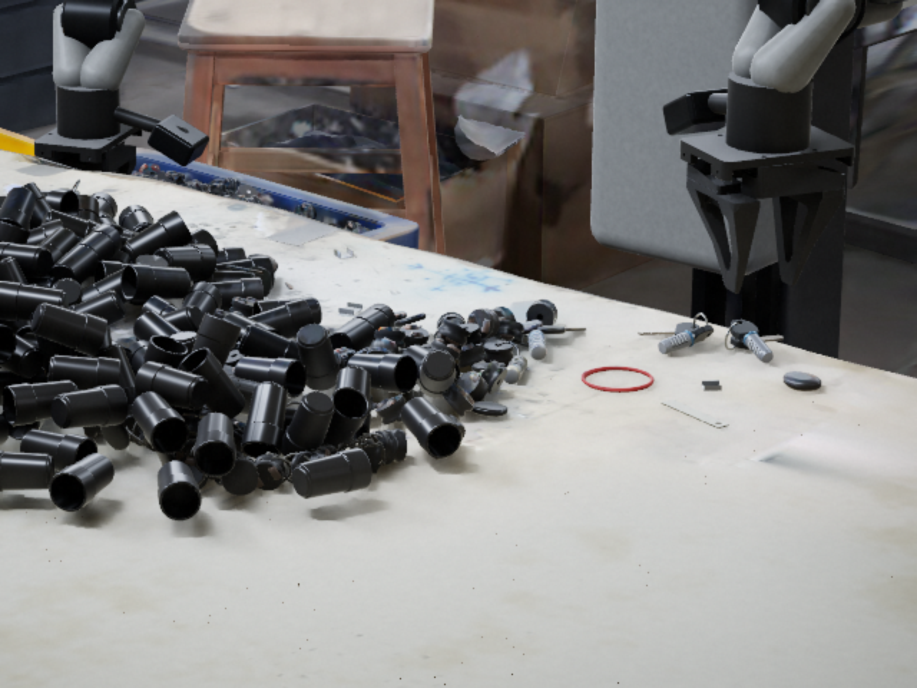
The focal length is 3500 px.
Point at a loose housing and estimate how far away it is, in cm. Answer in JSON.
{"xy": [431, 374], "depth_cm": 226.2}
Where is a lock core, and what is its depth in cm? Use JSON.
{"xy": [745, 331], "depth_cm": 240.1}
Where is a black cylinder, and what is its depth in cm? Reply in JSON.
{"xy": [164, 379], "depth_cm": 216.5}
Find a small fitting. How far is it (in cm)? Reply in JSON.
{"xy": [489, 321], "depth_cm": 239.1}
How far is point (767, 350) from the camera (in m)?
2.381
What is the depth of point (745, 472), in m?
2.192
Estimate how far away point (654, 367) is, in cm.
237.9
